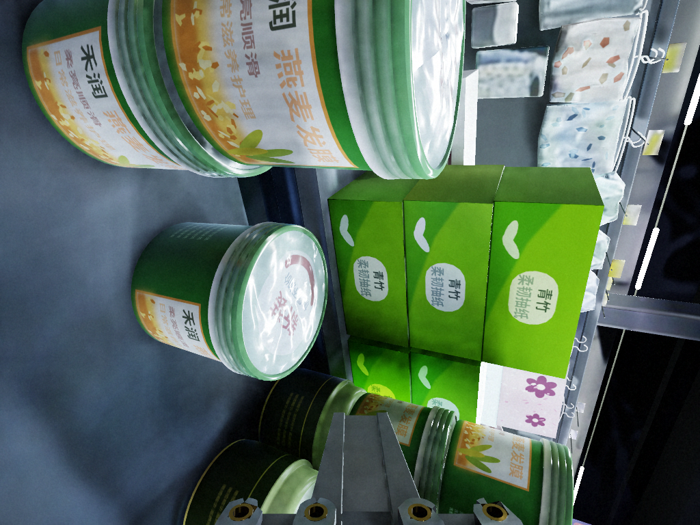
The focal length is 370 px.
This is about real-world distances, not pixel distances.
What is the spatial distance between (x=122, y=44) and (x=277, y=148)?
6.5 cm

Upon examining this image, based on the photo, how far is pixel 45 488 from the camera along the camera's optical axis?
20.1cm

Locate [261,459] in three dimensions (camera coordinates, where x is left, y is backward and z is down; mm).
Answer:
(74, -309, 166)

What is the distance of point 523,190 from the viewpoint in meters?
0.339

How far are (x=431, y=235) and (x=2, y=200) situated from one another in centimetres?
30.8

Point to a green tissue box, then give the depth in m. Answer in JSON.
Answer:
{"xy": [462, 253], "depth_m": 0.358}

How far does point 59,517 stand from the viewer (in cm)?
20.9

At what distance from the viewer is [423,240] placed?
368mm

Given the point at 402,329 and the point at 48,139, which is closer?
the point at 48,139

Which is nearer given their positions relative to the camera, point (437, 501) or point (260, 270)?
point (260, 270)

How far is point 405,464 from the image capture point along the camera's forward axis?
0.401ft

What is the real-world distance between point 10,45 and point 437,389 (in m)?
0.470

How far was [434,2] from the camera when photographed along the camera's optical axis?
0.373 feet

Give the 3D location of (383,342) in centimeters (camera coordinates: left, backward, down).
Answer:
(-4.3, -46.8, 10.2)

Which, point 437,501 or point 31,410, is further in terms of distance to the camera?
point 437,501

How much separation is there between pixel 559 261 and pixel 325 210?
0.746 ft

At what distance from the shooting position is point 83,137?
0.592ft

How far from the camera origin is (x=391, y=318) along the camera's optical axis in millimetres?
431
